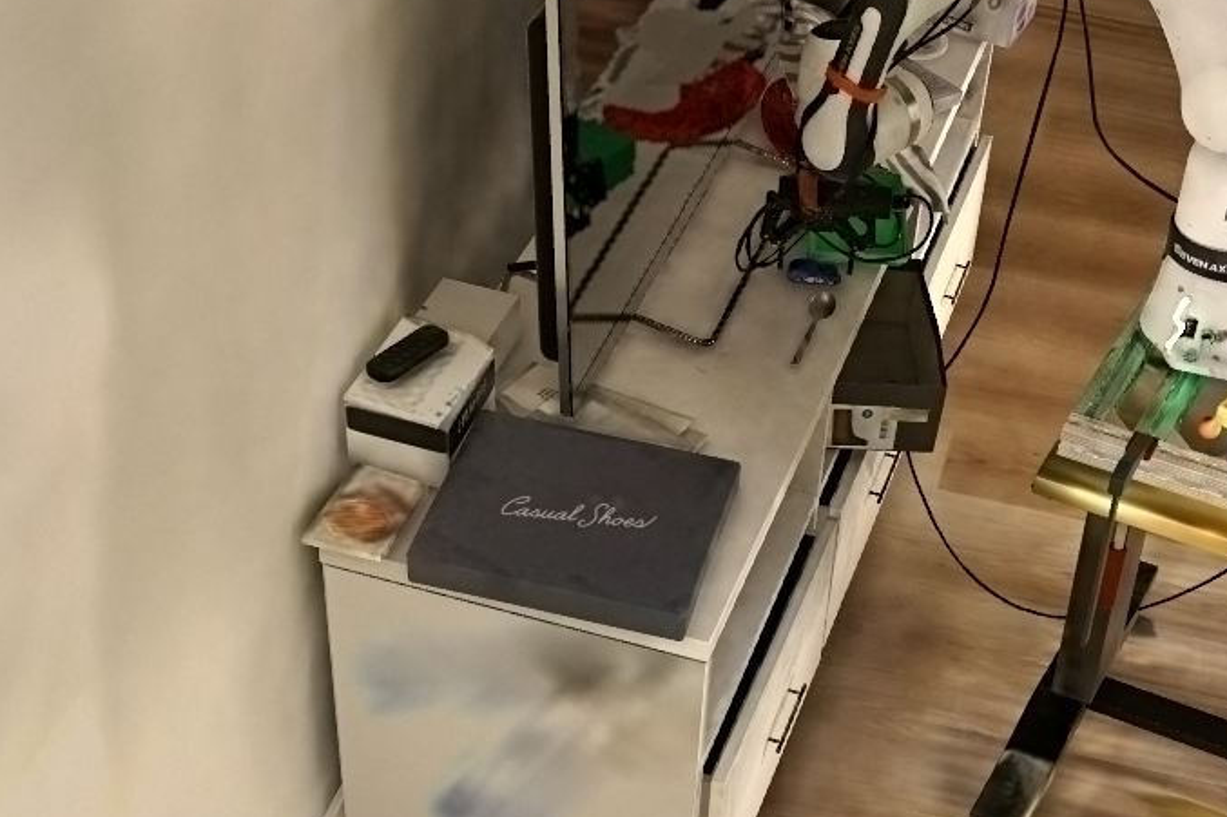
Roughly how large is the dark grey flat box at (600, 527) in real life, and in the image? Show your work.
Actual span ≈ 31.4 cm
Endpoints: (438, 491), (713, 552)
Span in the image = √((713 - 438)² + (552 - 491)²) = 282 px
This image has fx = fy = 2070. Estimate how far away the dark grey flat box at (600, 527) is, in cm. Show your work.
Depth = focal length × actual span / span in the image = 2070 × 31.4 / 282 = 230.5 cm
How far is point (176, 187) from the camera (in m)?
1.804
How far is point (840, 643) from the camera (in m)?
3.134
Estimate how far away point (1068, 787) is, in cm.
296.8
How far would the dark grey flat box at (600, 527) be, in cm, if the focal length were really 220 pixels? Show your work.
Depth = focal length × actual span / span in the image = 220 × 31.4 / 282 = 24.5 cm
